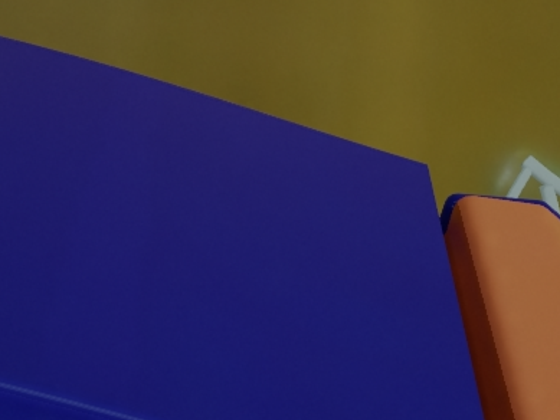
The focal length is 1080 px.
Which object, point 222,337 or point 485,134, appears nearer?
point 222,337

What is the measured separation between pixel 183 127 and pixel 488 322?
0.037m

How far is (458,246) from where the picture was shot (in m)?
0.119

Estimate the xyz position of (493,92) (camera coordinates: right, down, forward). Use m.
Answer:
(0.055, -0.030, 0.277)

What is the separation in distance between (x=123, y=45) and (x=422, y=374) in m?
0.209

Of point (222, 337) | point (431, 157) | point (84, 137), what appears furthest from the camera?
point (431, 157)

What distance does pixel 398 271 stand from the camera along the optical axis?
0.100 meters

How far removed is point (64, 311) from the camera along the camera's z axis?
79 millimetres

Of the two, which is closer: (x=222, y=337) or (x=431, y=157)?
(x=222, y=337)

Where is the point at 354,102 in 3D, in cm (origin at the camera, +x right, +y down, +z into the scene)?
(1.9, -2.8, 27.8)

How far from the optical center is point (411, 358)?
0.088 metres

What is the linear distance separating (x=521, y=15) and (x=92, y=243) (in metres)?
0.215

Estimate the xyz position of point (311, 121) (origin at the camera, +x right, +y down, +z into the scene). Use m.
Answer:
(0.008, -0.023, 0.277)

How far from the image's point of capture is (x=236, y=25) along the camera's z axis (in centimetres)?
28.1

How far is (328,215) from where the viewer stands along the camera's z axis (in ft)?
0.347

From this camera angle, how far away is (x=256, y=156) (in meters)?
0.112

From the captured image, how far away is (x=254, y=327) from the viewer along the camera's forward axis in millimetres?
85

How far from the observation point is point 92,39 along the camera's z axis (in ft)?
0.924

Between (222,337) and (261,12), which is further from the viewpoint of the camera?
(261,12)

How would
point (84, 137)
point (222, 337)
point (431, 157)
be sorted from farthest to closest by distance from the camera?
point (431, 157) > point (84, 137) > point (222, 337)

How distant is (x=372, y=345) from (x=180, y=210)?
0.022 metres

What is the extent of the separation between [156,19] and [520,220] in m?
0.180
